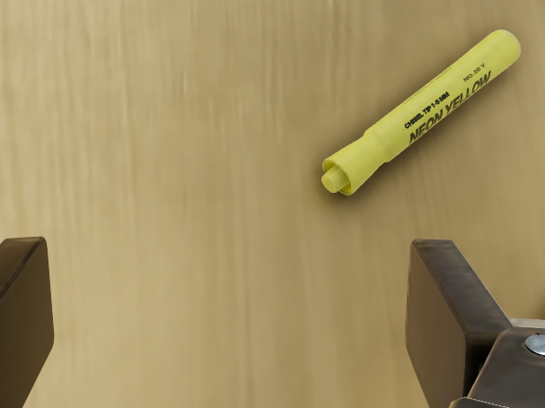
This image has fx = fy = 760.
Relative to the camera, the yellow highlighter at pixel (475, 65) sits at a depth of 0.35 metres.
